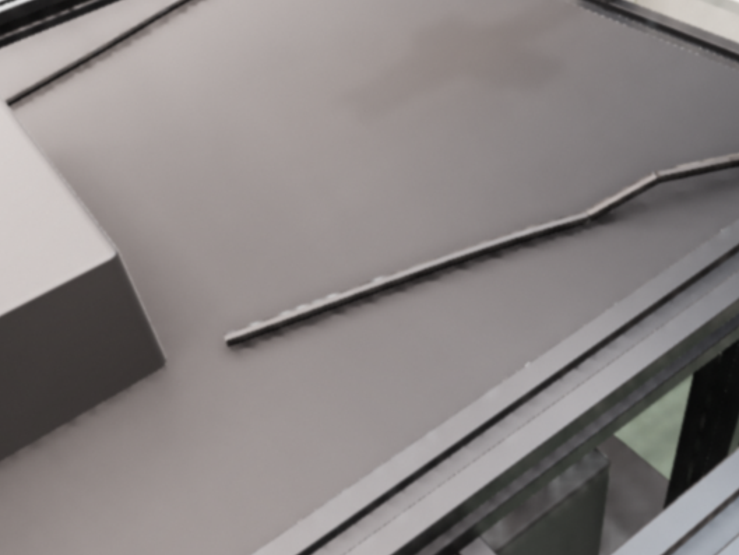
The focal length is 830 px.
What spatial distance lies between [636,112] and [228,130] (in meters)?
0.240

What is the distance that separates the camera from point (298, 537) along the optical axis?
0.908ft

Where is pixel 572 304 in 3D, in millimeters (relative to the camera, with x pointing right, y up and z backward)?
(90, -12, -369)

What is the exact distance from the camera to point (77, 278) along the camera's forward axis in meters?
0.318

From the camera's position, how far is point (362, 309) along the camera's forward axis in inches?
15.04

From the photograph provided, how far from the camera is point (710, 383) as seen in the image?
444 mm

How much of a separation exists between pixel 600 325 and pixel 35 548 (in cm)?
23.4

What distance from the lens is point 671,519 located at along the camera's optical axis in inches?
10.46

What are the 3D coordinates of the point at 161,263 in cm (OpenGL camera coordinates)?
(-10.7, 0.7, -42.3)

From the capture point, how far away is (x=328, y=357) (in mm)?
364

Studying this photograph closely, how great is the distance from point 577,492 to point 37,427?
0.370 m

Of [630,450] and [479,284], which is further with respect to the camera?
[630,450]

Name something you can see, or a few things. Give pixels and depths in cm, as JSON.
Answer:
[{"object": "cable", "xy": [172, 7], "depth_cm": 63.0}]

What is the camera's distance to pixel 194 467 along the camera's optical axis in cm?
33.1

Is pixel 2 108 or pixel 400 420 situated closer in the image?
pixel 400 420

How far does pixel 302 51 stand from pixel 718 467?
397 millimetres

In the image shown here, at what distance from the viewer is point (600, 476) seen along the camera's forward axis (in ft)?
1.895
